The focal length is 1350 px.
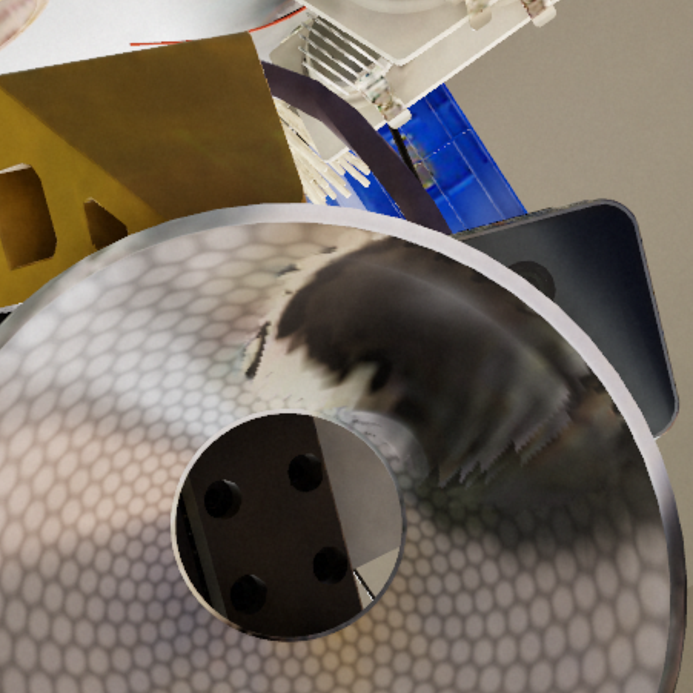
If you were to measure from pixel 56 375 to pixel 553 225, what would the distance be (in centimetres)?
11.0

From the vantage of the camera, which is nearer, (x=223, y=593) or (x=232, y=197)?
(x=232, y=197)

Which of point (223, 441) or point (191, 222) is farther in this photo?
point (223, 441)

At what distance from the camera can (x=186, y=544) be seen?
216 mm

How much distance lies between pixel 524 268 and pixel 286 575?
6.4cm

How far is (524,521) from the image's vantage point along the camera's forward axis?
152mm

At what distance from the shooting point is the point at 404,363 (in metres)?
0.153

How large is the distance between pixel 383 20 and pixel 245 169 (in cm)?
85.3

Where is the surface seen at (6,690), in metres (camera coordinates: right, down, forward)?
(-0.035, 0.036, 0.138)

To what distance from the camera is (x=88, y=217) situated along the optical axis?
14.4 centimetres

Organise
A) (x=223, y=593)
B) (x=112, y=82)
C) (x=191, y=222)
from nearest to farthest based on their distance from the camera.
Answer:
(x=191, y=222)
(x=112, y=82)
(x=223, y=593)

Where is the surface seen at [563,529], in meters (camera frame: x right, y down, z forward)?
(0.023, 0.020, 0.145)

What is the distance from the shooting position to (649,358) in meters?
0.226

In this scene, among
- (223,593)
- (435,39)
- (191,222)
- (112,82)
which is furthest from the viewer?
(435,39)

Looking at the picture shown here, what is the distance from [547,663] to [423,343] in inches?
1.46

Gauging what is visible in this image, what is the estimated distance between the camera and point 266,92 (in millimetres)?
155

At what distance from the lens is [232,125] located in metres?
0.149

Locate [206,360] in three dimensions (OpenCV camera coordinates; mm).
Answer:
(-16, 2, 156)

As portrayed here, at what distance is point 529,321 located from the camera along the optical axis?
12.9 cm

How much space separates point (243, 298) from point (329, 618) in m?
0.093

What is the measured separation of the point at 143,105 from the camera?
150mm

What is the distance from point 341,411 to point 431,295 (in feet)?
0.123

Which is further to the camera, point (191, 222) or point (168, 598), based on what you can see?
point (168, 598)
